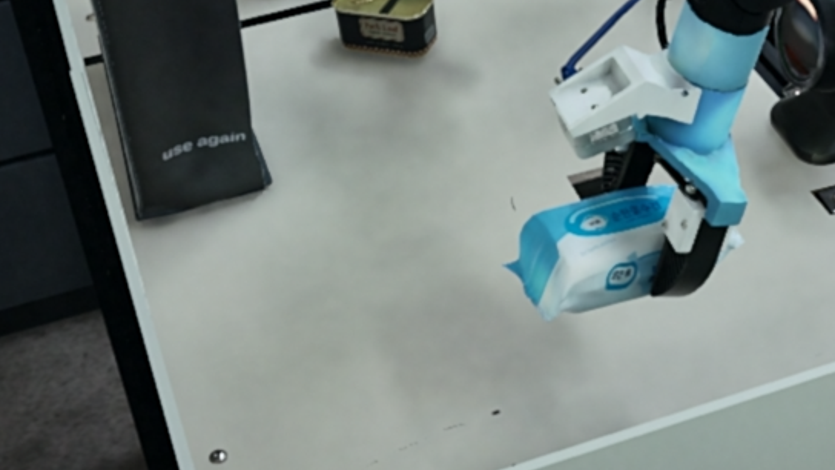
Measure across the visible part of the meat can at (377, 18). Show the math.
True size ≈ 10.0 cm
Endpoints: (334, 13), (435, 25)
Size in the image = √((435 - 334)² + (25 - 13)²) = 102 px
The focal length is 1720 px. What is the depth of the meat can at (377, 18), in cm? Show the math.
Depth = focal length × true size / size in the image = 1720 × 10.0 / 102 = 168.6 cm
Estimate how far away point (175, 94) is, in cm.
147.9
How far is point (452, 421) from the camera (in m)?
1.286
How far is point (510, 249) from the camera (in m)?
1.449
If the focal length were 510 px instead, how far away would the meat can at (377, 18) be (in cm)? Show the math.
Depth = focal length × true size / size in the image = 510 × 10.0 / 102 = 50.0 cm
